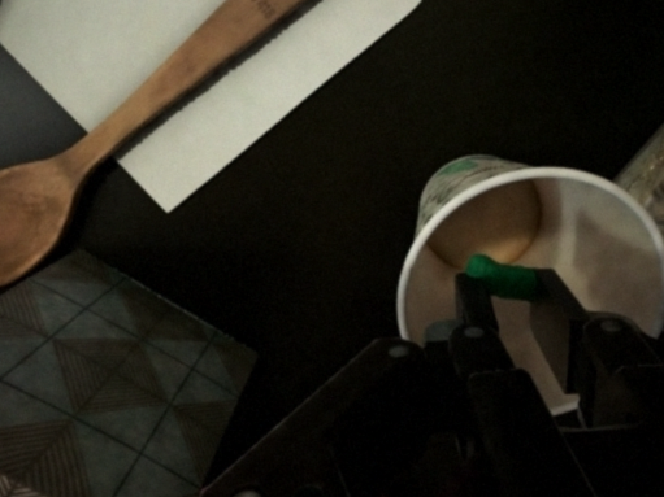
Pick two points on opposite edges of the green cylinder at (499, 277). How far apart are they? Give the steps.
Physical size ≈ 2.3 cm
Opposite edges: (465, 269), (535, 287)
Size in pixels = √((535 - 465)² + (287 - 269)²) = 72 px
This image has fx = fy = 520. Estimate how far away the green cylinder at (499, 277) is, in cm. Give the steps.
Depth = focal length · physical size / size in pixels = 520 · 2.3 / 72 = 16.6 cm
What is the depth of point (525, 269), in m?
0.163
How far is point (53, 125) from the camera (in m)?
0.258
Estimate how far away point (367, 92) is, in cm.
25.6
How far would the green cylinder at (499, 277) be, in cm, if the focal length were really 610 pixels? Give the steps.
Depth = focal length · physical size / size in pixels = 610 · 2.3 / 72 = 19.5 cm
